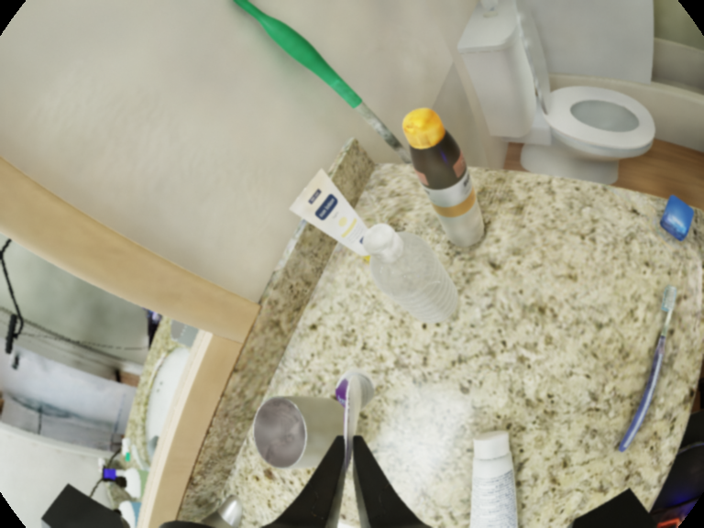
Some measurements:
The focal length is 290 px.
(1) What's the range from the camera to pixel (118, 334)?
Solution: 0.253 meters
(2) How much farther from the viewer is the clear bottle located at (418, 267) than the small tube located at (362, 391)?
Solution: 0.054 meters
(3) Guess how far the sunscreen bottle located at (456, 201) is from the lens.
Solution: 0.275 meters
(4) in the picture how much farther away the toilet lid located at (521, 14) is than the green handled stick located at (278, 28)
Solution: 0.277 meters
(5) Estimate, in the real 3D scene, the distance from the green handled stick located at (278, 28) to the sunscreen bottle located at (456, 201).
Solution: 0.314 meters
